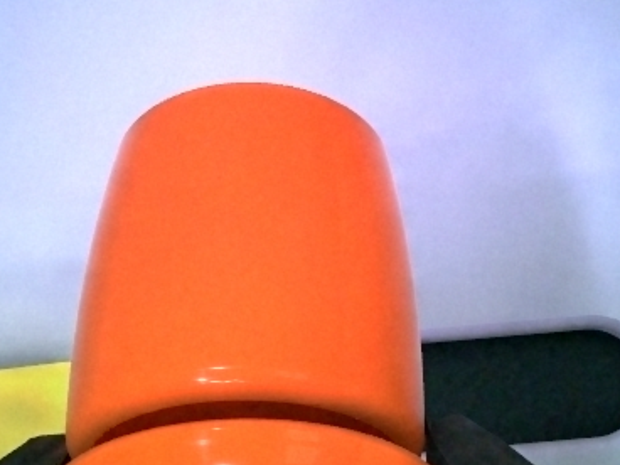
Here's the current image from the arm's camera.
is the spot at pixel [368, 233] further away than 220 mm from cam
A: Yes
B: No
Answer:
B: No
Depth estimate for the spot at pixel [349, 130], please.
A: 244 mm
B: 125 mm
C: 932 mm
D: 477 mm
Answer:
B: 125 mm
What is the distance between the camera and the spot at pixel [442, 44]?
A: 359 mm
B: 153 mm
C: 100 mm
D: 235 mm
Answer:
D: 235 mm
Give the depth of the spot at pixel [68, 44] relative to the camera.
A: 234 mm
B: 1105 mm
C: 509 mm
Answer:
A: 234 mm
